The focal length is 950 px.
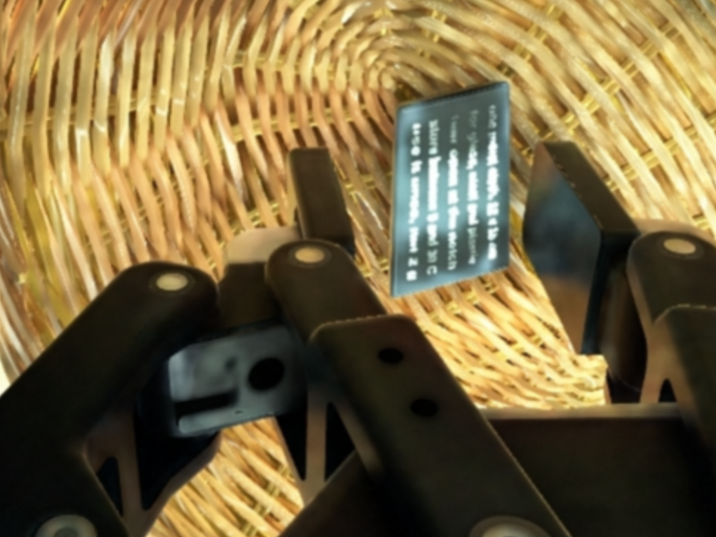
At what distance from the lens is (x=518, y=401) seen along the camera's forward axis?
224 millimetres

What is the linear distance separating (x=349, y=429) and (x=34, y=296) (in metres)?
0.079

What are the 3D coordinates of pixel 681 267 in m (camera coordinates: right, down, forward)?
(0.041, 0.000, 0.128)

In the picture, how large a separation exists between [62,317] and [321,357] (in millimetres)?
72

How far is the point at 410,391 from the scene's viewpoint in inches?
3.74

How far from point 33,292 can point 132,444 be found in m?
0.056

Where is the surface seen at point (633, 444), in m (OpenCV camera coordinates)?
(0.027, 0.018, 0.100)

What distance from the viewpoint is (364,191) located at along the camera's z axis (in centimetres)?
18.8

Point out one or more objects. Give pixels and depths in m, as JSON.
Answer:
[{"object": "dark rectangular packet", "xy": [471, 175], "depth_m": 0.177}]

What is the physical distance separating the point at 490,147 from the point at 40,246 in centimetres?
8.1

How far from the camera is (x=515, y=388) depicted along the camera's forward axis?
224mm

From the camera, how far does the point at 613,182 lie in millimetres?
189

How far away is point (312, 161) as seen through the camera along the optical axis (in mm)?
159

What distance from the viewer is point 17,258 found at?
14.1 centimetres

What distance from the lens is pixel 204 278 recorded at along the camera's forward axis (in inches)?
4.73
